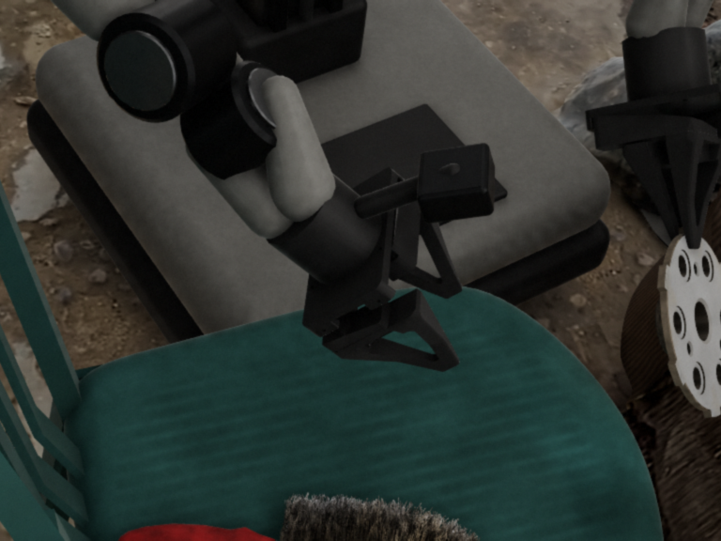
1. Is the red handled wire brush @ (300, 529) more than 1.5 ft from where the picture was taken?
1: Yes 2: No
1: Yes
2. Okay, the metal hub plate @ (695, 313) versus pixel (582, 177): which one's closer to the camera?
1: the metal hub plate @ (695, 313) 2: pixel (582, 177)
1: the metal hub plate @ (695, 313)
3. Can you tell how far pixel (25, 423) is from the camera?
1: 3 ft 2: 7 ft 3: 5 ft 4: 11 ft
3: 5 ft
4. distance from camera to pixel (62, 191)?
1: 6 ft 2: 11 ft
1: 6 ft
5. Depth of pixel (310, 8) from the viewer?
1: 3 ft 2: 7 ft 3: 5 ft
3: 5 ft
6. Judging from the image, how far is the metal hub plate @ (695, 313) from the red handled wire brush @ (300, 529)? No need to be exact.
1 ft.
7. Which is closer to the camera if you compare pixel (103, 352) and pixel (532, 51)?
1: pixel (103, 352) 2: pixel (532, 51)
1: pixel (103, 352)
